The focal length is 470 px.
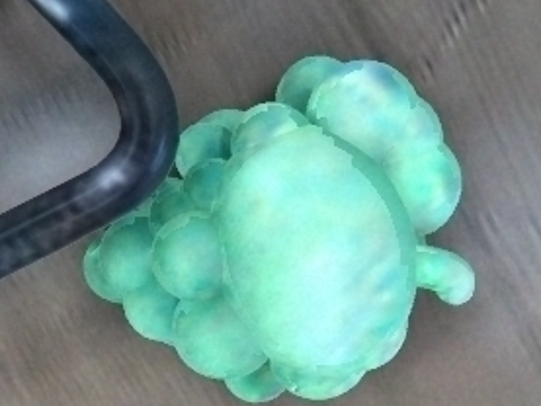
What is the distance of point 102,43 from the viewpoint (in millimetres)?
73

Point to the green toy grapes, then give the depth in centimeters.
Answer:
(311, 289), 6.9 centimeters

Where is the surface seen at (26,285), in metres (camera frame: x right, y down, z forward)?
(-0.054, 0.020, 0.118)

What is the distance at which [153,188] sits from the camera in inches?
3.01

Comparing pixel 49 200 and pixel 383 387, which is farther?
pixel 383 387

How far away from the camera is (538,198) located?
0.107 m

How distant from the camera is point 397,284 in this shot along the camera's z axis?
72mm

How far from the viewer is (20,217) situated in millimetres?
75

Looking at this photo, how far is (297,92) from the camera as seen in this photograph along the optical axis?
96mm

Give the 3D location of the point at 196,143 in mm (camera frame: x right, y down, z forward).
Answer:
(-12, -10, 88)

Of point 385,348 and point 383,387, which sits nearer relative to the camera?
point 385,348

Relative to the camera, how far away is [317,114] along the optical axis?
0.083 meters

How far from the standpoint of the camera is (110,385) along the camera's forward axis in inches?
4.50

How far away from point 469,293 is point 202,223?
4.8cm

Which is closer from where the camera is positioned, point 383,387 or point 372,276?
point 372,276

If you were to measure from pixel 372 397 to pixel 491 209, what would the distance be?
0.178ft

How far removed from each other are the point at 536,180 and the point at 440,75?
0.034 meters
